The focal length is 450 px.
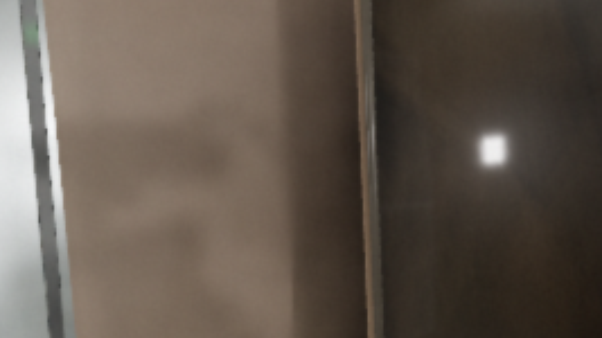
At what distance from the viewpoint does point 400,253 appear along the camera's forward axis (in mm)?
152

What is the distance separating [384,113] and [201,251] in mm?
80

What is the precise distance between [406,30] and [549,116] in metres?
0.084

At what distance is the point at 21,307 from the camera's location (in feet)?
0.866

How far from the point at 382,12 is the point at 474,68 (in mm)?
45

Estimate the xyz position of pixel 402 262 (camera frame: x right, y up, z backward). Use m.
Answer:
(0.037, -0.033, -0.153)

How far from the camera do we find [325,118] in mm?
182

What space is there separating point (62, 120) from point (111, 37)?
2.9 centimetres

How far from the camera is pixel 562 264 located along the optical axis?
190 mm

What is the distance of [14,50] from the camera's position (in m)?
0.262

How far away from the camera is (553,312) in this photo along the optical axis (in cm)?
18.9

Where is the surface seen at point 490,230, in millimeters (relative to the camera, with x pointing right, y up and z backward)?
(78, -25, -170)

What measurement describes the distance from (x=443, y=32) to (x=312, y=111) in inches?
2.27

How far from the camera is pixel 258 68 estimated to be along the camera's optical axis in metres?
0.172

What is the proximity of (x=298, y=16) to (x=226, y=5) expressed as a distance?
2.7 centimetres

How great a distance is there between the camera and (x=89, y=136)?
0.154 meters

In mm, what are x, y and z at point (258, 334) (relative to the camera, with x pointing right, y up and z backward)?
(-14, -64, -174)

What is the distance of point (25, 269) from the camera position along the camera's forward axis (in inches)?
10.41
